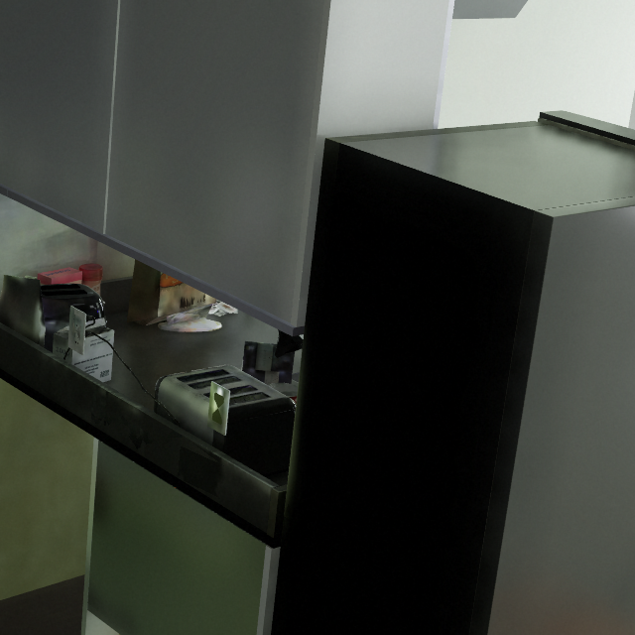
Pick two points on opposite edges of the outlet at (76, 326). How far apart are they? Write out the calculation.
Physical span ~ 10.6 cm
Opposite edges: (75, 351), (78, 309)
Apparent span = sqrt((78 - 75)**2 + (351 - 309)**2) = 42 px
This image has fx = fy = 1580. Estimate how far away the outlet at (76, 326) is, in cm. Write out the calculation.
Depth = focal length * physical span / apparent span = 1580 * 10.6 / 42 = 398.8 cm
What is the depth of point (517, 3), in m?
5.111
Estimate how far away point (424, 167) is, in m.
3.011
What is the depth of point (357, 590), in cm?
327.4
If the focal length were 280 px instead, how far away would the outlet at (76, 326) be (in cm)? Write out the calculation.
Depth = focal length * physical span / apparent span = 280 * 10.6 / 42 = 70.7 cm
